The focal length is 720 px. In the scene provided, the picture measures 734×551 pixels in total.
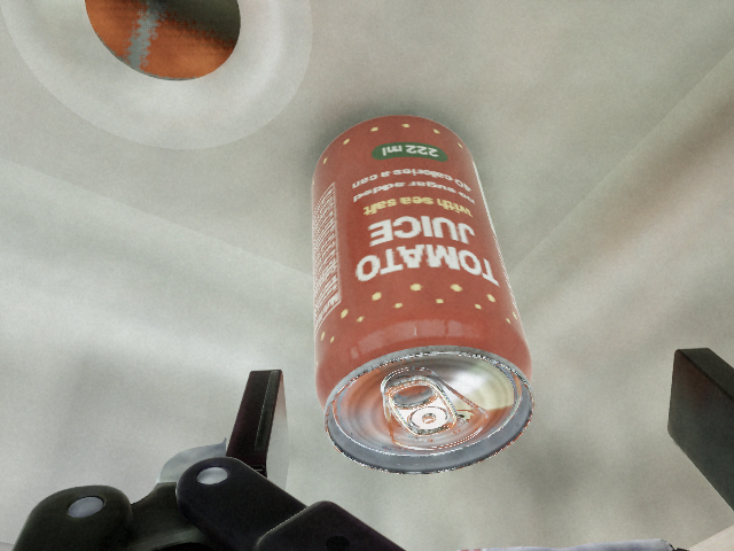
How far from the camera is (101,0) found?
0.214 metres

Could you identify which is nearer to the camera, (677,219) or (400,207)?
(400,207)

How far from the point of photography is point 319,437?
0.293m

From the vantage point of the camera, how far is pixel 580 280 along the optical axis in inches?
11.42

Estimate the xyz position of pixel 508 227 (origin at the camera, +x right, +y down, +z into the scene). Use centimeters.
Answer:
(5.4, -1.8, 27.7)

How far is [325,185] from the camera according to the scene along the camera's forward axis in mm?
226

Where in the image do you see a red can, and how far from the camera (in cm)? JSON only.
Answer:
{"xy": [387, 180], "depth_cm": 20.8}

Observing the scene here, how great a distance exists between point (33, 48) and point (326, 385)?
0.448ft

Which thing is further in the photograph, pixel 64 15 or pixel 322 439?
pixel 322 439

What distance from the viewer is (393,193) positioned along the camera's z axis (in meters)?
0.203

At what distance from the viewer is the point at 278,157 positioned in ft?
0.817

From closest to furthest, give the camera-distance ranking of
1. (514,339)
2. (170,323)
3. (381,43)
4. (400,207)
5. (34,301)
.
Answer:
(514,339)
(400,207)
(381,43)
(34,301)
(170,323)

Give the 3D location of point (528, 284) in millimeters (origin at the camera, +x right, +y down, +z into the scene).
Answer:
(66, 4, 297)

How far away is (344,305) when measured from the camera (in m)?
0.183

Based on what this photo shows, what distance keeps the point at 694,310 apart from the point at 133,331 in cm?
20.7

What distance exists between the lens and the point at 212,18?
0.723 ft

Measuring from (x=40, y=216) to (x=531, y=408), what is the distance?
18.1 cm

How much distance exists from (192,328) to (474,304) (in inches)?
5.60
